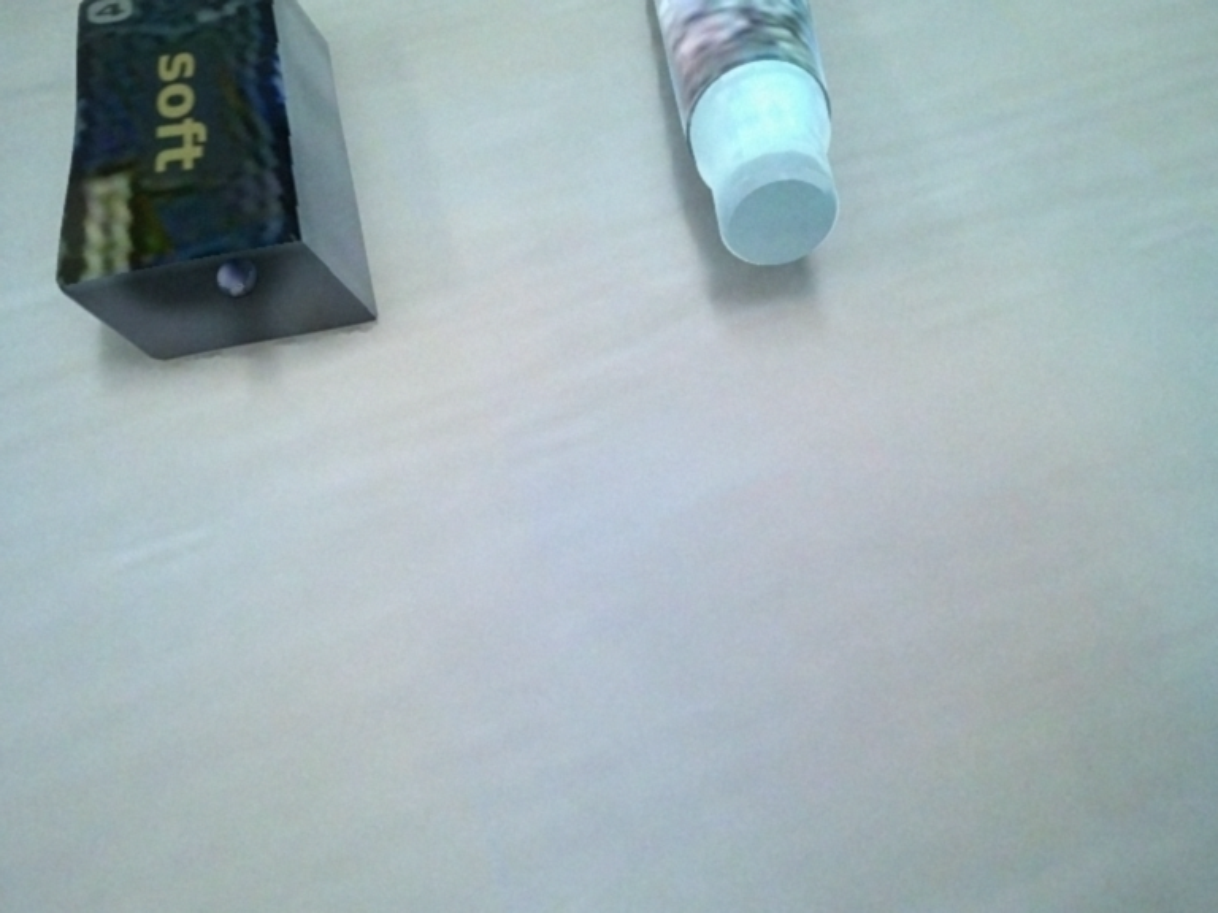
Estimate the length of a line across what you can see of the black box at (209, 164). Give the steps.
Actual span ~ 6.4 cm
Edge pixels: (66, 191), (345, 140)
Span in pixels = sqrt((345 - 66)**2 + (191 - 140)**2) = 284 px
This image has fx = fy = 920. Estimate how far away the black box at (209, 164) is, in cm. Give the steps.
Distance = focal length * actual span / span in pixels = 920 * 6.4 / 284 = 20.7 cm
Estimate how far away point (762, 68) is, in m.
0.191
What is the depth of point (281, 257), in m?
0.186
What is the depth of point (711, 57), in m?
0.201
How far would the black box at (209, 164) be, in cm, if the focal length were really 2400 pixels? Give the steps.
Distance = focal length * actual span / span in pixels = 2400 * 6.4 / 284 = 54.1 cm
